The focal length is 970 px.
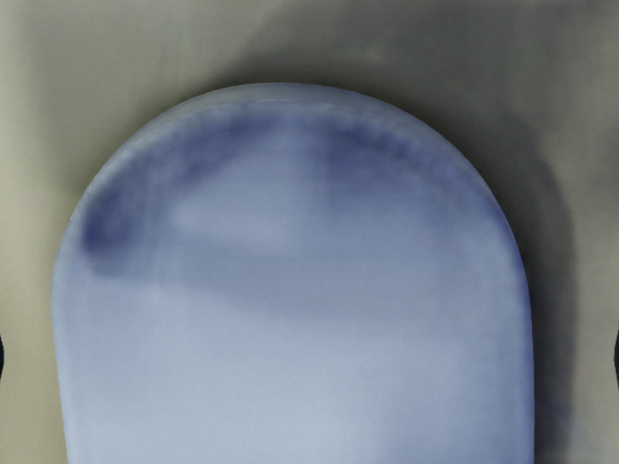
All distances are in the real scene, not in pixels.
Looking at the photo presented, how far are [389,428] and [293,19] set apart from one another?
0.247 feet

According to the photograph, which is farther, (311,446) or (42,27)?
(311,446)

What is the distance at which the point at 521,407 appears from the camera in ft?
0.556

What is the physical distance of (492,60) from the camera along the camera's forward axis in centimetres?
14.5

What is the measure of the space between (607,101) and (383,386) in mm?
61

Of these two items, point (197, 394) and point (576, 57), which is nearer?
point (576, 57)

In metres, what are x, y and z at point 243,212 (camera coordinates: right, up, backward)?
(-0.010, 0.003, -0.148)

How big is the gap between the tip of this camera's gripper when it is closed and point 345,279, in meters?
0.017

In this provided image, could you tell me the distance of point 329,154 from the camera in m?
0.142

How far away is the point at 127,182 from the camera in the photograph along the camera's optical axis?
0.146 meters

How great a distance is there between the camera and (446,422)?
173 mm

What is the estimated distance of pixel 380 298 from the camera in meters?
0.157

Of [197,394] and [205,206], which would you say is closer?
[205,206]

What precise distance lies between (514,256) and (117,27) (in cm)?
6.9

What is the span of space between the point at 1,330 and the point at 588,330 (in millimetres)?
106

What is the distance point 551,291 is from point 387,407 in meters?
0.035

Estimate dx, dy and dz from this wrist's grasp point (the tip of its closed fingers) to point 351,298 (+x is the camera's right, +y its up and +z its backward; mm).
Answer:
(7, 2, -17)

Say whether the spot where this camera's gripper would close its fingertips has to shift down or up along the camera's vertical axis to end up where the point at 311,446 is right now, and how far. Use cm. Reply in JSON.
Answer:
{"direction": "down", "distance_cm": 2.7}

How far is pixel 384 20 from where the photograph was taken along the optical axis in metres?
0.142

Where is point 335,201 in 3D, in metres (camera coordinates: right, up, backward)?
(0.004, 0.005, -0.147)

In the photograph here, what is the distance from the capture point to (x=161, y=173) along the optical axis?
0.145 m

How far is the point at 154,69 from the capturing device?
148 millimetres

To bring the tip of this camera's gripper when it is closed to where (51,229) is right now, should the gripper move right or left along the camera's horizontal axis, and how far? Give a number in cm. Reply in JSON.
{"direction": "left", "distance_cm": 4.3}

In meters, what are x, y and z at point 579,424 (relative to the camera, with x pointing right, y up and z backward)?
(0.053, -0.038, -0.189)
